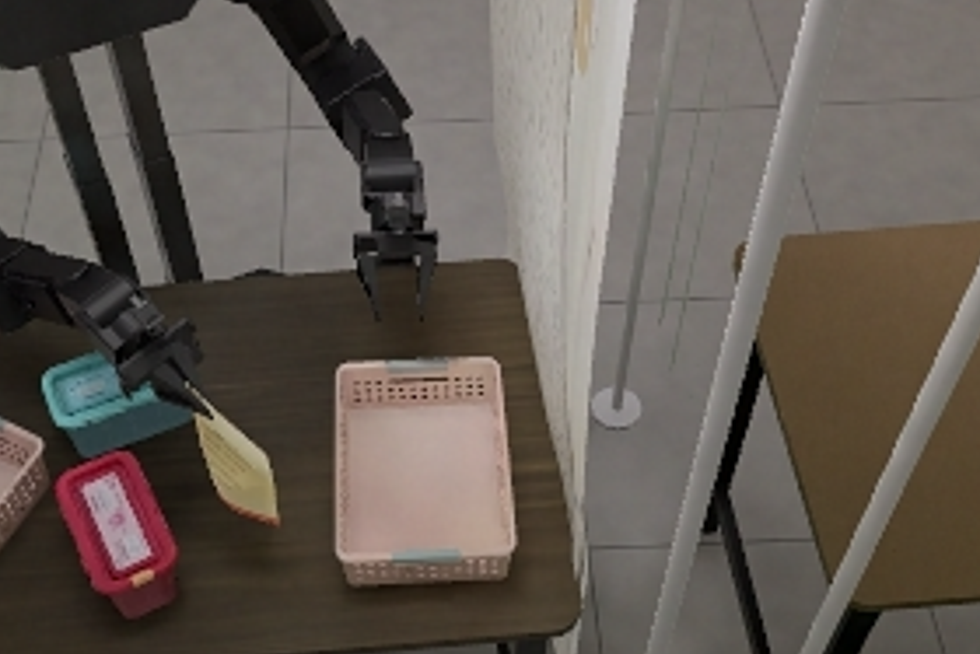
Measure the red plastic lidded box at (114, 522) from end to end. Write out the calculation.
Real size ~ 19.4 cm
Edge pixels: (87, 461), (152, 608)
Size in pixels = sqrt((152 - 87)**2 + (608 - 461)**2) = 161 px
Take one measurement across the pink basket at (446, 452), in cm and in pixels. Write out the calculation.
Real size ~ 21.9 cm
Edge pixels: (336, 470), (510, 470)
Size in pixels = 510 - 336 = 174 px
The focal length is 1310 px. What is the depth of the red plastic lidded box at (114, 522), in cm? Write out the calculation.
Distance from the camera = focal length * real size / size in pixels = 1310 * 19.4 / 161 = 157.9 cm
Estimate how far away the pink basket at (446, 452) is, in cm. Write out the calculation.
Distance from the camera = focal length * real size / size in pixels = 1310 * 21.9 / 174 = 164.9 cm
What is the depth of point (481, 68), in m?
3.298
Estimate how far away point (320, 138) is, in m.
3.161
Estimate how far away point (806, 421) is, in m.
1.715
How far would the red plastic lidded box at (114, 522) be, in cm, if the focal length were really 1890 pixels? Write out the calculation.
Distance from the camera = focal length * real size / size in pixels = 1890 * 19.4 / 161 = 227.7 cm
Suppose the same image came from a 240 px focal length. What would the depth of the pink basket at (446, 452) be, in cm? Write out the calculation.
Distance from the camera = focal length * real size / size in pixels = 240 * 21.9 / 174 = 30.2 cm
